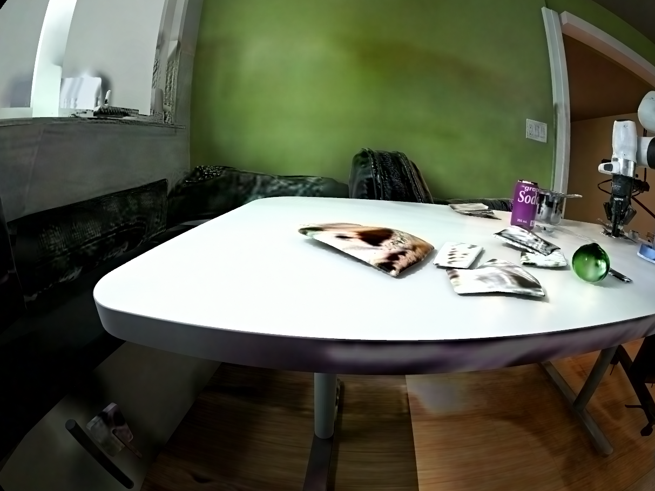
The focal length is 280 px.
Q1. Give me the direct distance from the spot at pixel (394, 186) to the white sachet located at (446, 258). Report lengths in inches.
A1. 30.4 inches

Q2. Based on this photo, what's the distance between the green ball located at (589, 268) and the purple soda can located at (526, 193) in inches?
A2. 13.6 inches

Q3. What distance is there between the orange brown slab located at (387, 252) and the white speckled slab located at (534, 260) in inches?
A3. 9.4 inches

